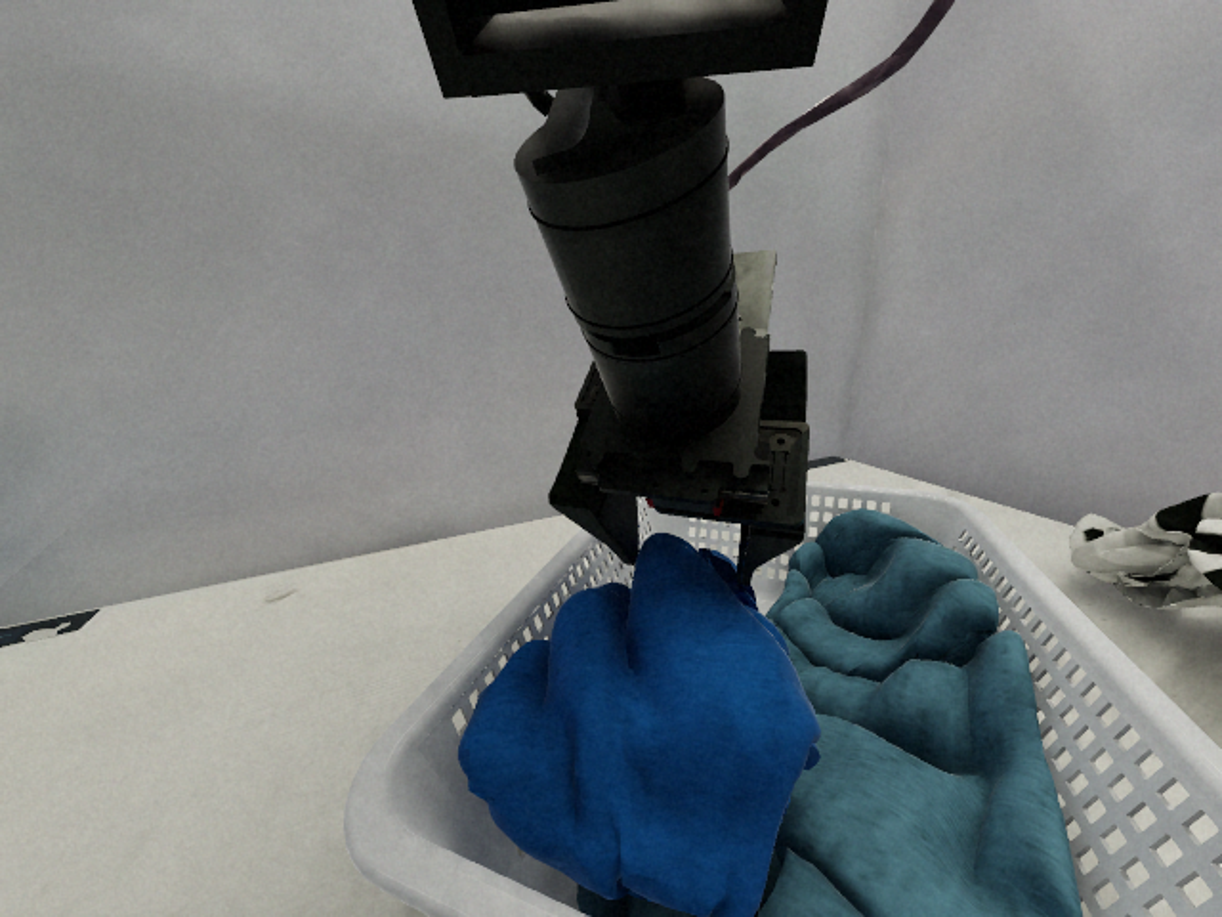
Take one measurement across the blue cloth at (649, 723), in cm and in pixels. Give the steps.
Physical span ≈ 15.5 cm
Opposite edges: (583, 886), (720, 552)
Span in pixels = √((720 − 583)² + (886 − 552)²) = 361 px
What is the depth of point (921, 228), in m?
0.675
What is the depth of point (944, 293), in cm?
65.9
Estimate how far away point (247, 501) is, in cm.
47.6
